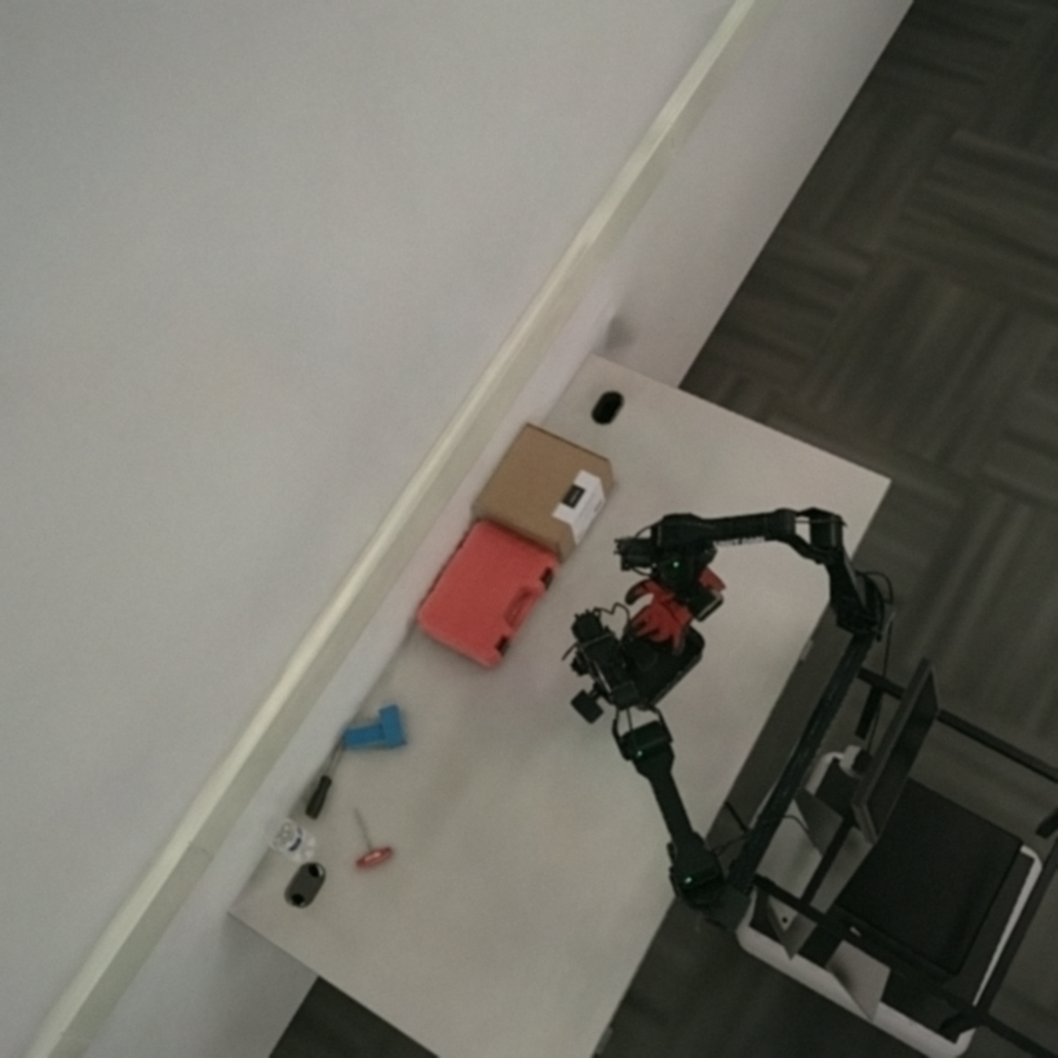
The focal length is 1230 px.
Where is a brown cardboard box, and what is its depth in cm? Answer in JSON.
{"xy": [562, 482], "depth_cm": 273.2}
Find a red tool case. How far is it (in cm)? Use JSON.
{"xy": [507, 562], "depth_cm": 271.1}
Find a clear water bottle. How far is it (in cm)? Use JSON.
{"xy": [288, 841], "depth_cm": 240.9}
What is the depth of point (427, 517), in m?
2.475
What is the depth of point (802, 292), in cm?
390.2
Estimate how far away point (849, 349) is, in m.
3.787
